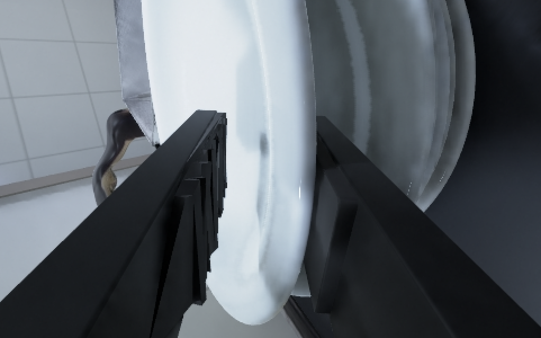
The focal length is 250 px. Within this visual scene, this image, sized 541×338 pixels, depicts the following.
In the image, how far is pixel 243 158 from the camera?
0.103 metres

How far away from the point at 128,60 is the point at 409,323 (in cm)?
42.5

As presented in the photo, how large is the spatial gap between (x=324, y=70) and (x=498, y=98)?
74 mm

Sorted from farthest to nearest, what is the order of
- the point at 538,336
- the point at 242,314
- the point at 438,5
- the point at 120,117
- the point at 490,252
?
the point at 120,117
the point at 490,252
the point at 242,314
the point at 438,5
the point at 538,336

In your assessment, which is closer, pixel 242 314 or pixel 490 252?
pixel 242 314

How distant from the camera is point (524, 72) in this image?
0.313ft

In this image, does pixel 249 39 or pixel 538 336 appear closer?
pixel 538 336

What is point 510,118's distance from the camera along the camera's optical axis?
10.2 cm

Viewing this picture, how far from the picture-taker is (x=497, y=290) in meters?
0.026

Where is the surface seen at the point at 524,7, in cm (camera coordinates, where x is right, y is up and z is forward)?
(9.2, 5.9, 9.0)

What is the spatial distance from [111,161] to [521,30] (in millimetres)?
488

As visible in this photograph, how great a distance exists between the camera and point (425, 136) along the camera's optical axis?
0.203 feet

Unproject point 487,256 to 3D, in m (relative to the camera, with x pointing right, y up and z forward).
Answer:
(0.100, -0.040, 0.123)

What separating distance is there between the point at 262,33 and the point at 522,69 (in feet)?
0.355

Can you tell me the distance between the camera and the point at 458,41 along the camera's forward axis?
0.289 feet

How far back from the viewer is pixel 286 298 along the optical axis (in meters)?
0.067

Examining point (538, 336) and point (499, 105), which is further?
point (499, 105)

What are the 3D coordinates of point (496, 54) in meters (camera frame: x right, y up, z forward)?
(0.089, 0.046, 0.099)

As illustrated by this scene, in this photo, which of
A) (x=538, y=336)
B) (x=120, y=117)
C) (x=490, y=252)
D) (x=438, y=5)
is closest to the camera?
(x=538, y=336)

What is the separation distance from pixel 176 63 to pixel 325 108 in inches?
4.86

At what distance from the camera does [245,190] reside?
0.107 m

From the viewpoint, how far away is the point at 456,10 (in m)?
0.086

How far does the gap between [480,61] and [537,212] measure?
6.5 centimetres
